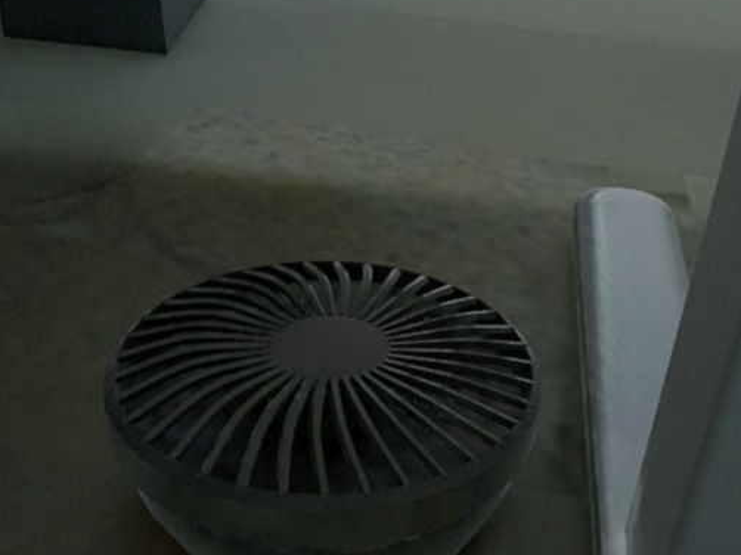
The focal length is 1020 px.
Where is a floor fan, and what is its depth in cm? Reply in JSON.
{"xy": [405, 406], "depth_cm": 45.4}
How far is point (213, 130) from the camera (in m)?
0.804
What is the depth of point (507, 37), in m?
1.000
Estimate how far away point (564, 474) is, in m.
0.560
